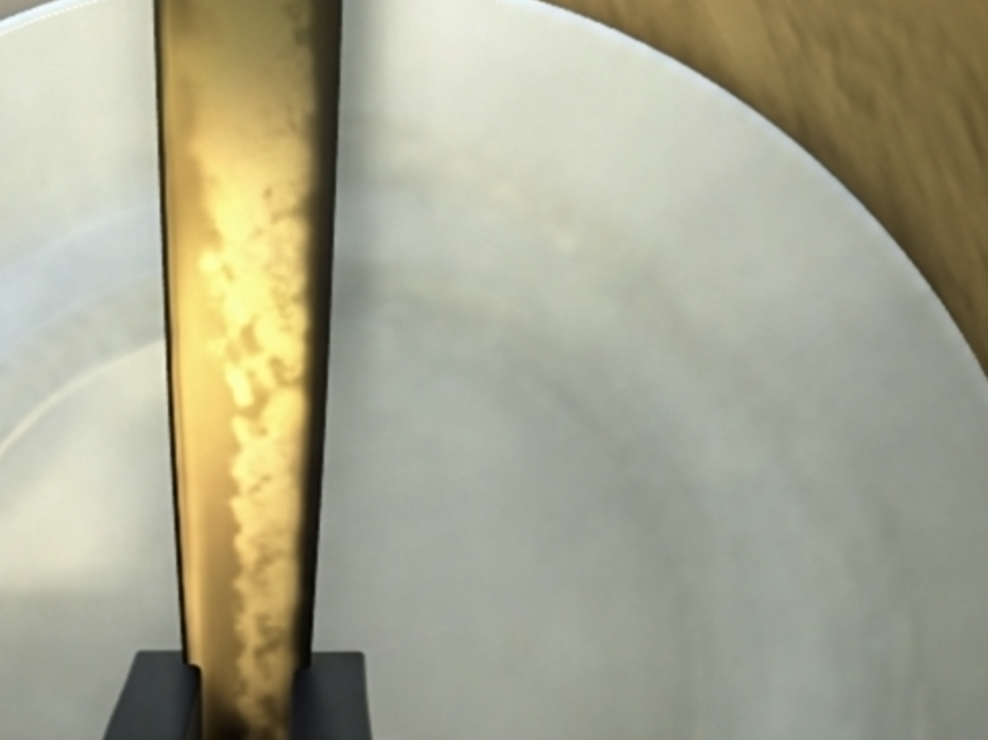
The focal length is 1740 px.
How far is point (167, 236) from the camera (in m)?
0.170
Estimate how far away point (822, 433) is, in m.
0.197
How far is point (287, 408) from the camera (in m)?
0.169
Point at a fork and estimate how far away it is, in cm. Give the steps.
Position in the image: (244, 290)
Edges: (168, 407), (325, 407)
Span in the image = 325 − 168 = 157 px
True span ≈ 1.5 cm
Depth = focal length × true span / span in the image = 1740 × 1.5 / 157 = 16.6 cm
